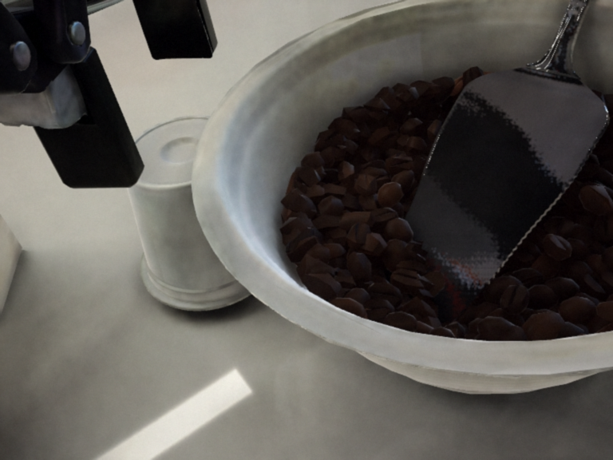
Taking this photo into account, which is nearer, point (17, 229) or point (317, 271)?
point (317, 271)

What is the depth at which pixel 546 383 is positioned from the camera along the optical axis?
0.152 meters

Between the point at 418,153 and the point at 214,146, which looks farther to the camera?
the point at 418,153

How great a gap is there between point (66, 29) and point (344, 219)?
0.095 meters

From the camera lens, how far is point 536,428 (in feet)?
0.564

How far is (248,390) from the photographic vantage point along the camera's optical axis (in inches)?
7.64

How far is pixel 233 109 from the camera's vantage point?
0.196 metres

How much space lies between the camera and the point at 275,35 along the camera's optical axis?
0.344m

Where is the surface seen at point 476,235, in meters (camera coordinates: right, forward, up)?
(0.049, 0.191, -0.002)

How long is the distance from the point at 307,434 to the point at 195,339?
5.1 centimetres

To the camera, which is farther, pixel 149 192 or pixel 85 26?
pixel 149 192

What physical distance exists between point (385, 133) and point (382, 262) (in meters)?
0.052

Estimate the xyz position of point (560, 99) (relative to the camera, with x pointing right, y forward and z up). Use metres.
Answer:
(0.079, 0.206, 0.041)

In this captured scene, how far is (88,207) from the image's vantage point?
0.268m

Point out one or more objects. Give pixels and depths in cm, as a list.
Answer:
- steel cake server (484, 170): 20.2 cm

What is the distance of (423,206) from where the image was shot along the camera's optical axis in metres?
0.202

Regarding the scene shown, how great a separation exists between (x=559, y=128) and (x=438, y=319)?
0.071 m

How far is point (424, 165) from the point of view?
0.710 ft
